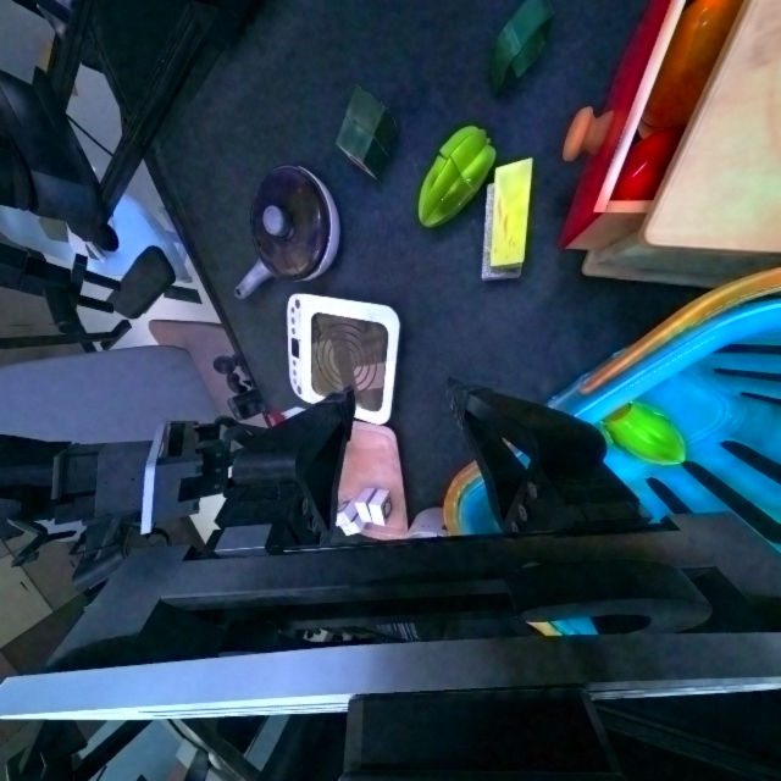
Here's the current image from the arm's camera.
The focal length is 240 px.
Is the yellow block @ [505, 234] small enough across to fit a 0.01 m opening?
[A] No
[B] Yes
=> [A] No
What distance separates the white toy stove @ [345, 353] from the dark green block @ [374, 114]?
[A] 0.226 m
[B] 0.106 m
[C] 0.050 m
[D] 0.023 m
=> [A] 0.226 m
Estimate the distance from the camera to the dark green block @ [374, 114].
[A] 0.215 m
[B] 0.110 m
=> [A] 0.215 m
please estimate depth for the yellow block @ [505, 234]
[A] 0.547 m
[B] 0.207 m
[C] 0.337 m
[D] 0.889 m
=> [B] 0.207 m
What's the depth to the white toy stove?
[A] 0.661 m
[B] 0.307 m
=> [B] 0.307 m
